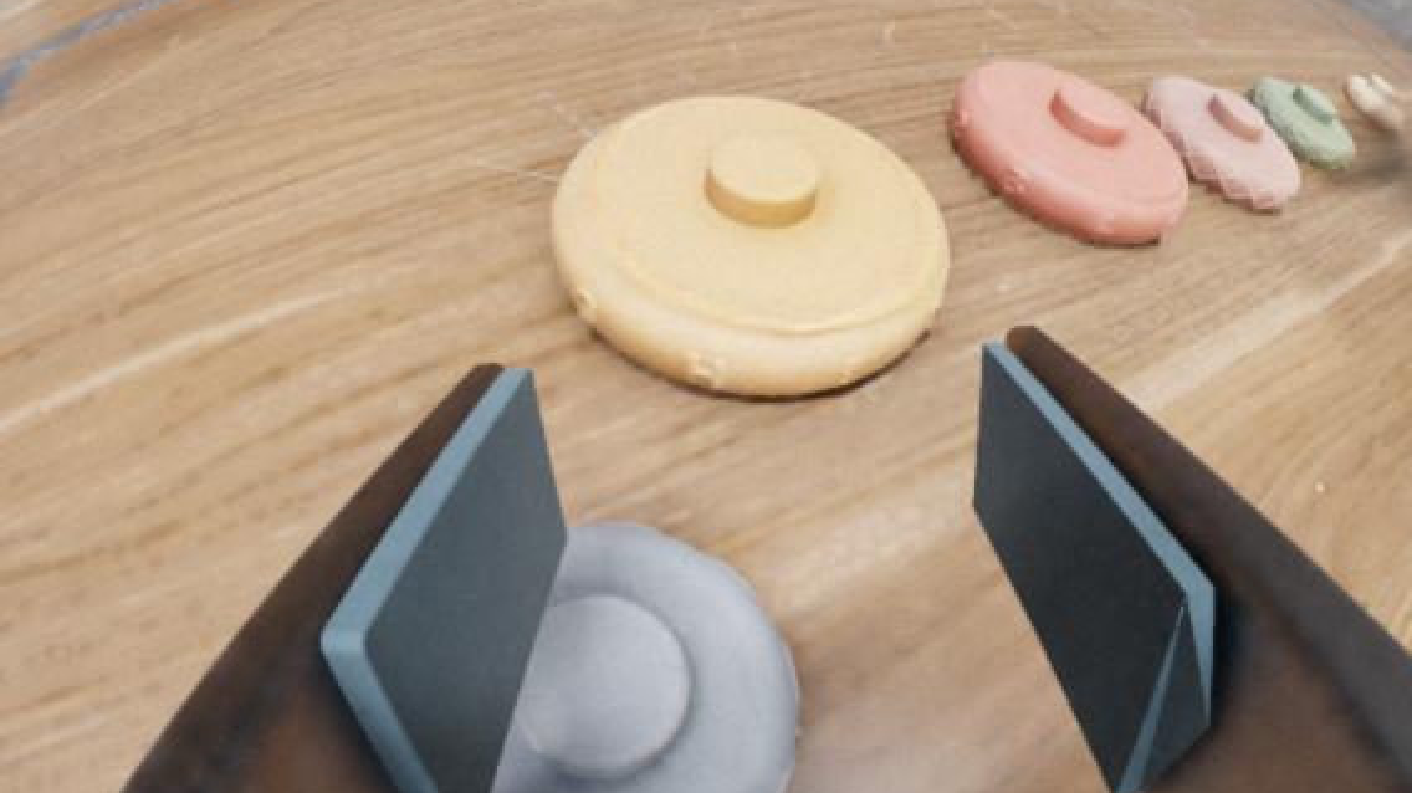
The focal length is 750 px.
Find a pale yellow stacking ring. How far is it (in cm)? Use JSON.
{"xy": [831, 224], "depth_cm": 16.0}
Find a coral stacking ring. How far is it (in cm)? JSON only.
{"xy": [1137, 192], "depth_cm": 19.9}
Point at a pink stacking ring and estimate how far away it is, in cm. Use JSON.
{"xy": [1231, 140], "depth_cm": 24.1}
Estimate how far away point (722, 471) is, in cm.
14.1
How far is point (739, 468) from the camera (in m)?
0.14
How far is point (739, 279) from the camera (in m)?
0.15
